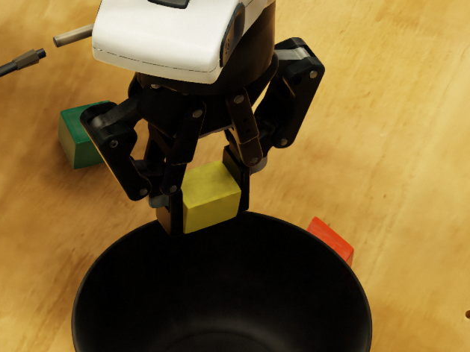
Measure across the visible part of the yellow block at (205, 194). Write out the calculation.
Actual size ≈ 3.4 cm
Opposite edges: (196, 167), (216, 223)
Apparent size = sqrt((216 - 196)^2 + (223 - 167)^2) = 59 px
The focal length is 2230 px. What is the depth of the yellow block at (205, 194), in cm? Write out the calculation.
Depth = focal length * actual size / apparent size = 2230 * 3.4 / 59 = 128.5 cm
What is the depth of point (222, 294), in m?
1.35
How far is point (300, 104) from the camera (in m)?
1.23
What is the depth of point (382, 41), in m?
1.51
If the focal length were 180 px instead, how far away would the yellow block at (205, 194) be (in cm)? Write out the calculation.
Depth = focal length * actual size / apparent size = 180 * 3.4 / 59 = 10.4 cm
